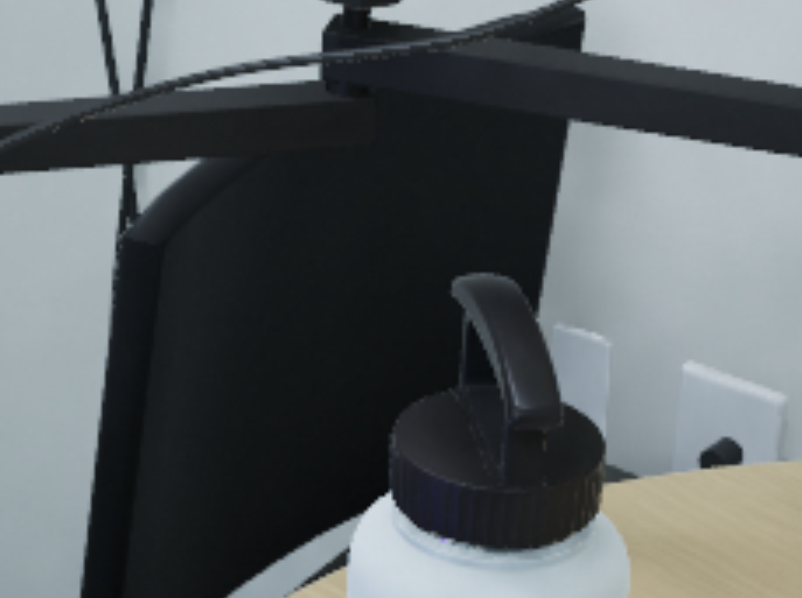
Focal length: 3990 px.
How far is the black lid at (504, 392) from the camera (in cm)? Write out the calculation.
True size ≈ 8.4 cm
Edges: (488, 545), (517, 283)
Size in pixels = sqrt((517 - 488)^2 + (545 - 283)^2) = 264 px
Depth = focal length * true size / size in pixels = 3990 * 8.4 / 264 = 127.0 cm
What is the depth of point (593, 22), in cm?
227.4
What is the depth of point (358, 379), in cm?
221.3
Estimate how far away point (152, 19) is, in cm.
247.8
